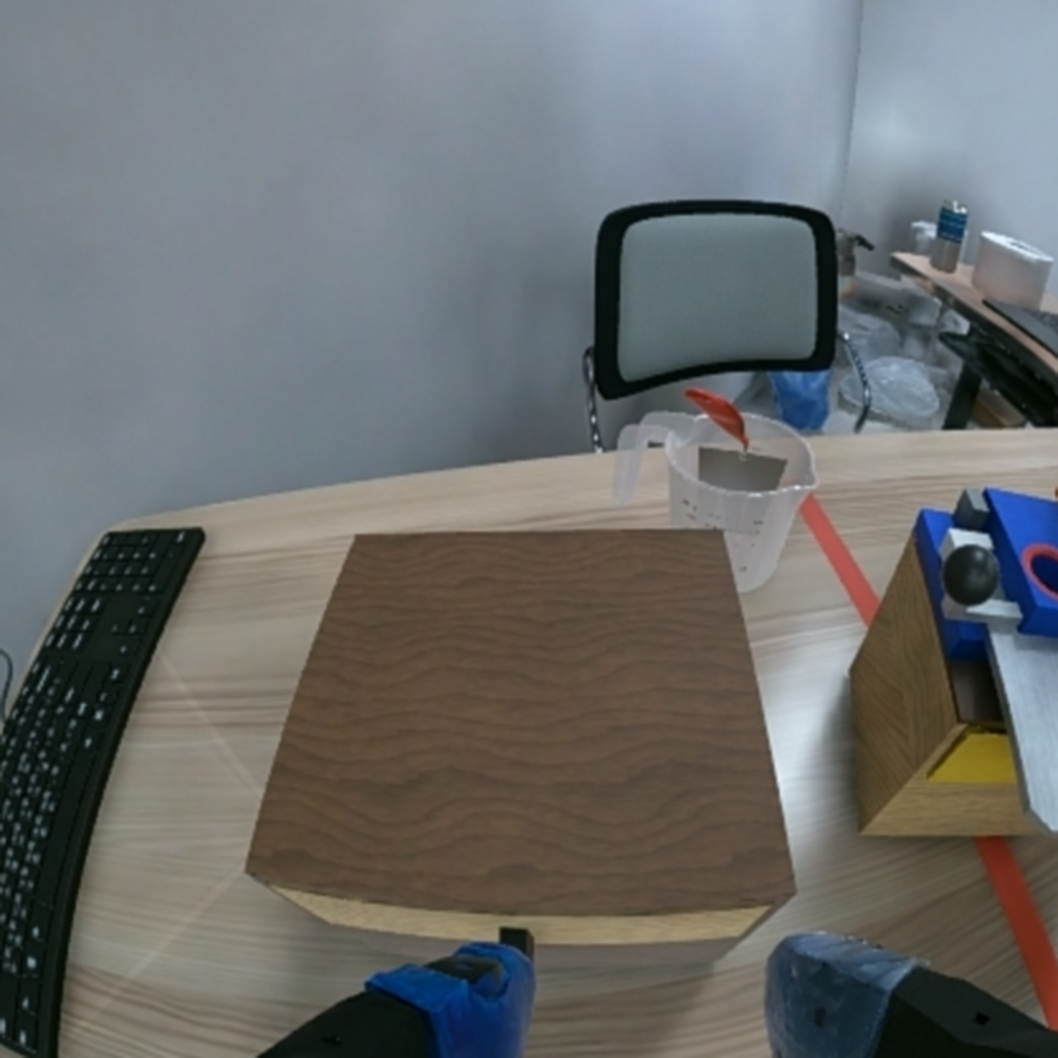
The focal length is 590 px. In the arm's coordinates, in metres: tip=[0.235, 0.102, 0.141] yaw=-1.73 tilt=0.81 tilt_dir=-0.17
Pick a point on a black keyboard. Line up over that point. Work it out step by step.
Black keyboard: at (39, 823)
Where the gripper would land: (623, 1006)
Offset right in the image ≈ -0.348 m
Offset up in the image ≈ 0.025 m
Image right, in the arm's axes = (cos(yaw), sin(yaw)) = (cos(-1.73), sin(-1.73)) = (-0.159, -0.987)
Image up, in the arm's axes = (-sin(yaw), cos(yaw)) = (0.987, -0.159)
Move = offset right * image right + offset up * image up = -0.348 * (-0.159, -0.987) + 0.025 * (0.987, -0.159) = (0.080, 0.340) m
Goal = tip + move = (0.235, 0.102) + (0.080, 0.340) = (0.315, 0.442) m
Length of the move = sqrt(0.080^2 + 0.340^2) = 0.349 m
Already lined up (within 0.02 m)? 0.349 >= 0.02, so no
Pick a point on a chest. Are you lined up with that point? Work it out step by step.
Chest: at (426, 780)
Where the gripper would land: (623, 1006)
Offset right in the image ≈ -0.058 m
Offset up in the image ≈ 0.053 m
Image right, in the arm's axes = (cos(yaw), sin(yaw)) = (cos(-1.73), sin(-1.73)) = (-0.159, -0.987)
Image up, in the arm's axes = (-sin(yaw), cos(yaw)) = (0.987, -0.159)
Move = offset right * image right + offset up * image up = -0.058 * (-0.159, -0.987) + 0.053 * (0.987, -0.159) = (0.062, 0.049) m
Goal = tip + move = (0.235, 0.102) + (0.062, 0.049) = (0.297, 0.151) m
Length of the move = sqrt(0.062^2 + 0.049^2) = 0.079 m
Lined up (within 0.02 m)? 0.079 >= 0.02, so no
